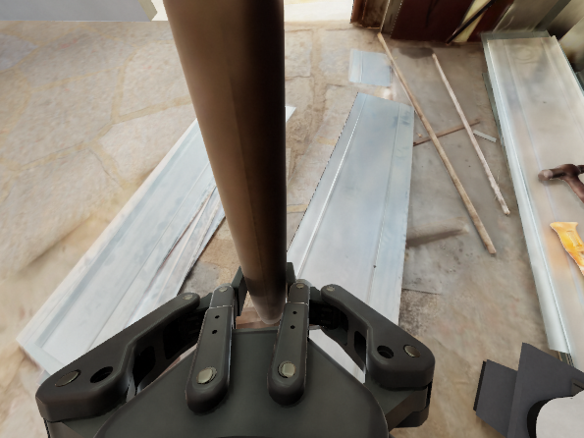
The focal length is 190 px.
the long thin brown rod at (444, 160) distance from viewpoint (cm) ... 72
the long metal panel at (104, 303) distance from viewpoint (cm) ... 63
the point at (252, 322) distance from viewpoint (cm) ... 20
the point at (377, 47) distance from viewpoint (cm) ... 100
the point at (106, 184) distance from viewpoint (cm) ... 82
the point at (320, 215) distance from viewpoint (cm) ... 49
